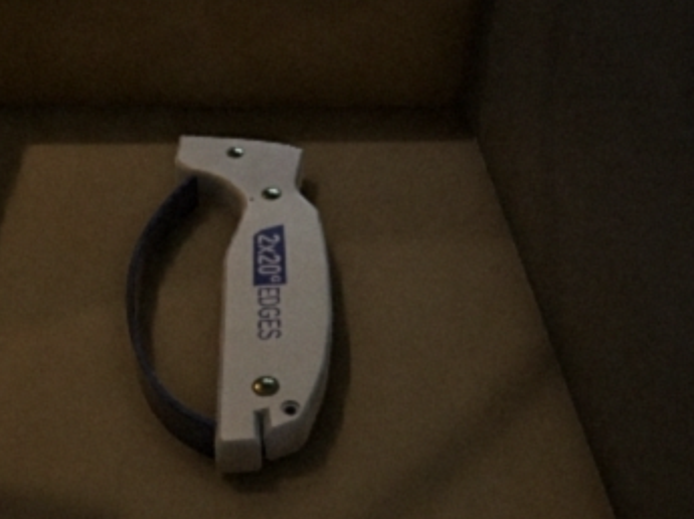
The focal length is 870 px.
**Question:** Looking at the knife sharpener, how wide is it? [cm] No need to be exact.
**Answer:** 6cm.

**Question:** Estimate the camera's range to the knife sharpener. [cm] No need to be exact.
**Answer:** 28cm.

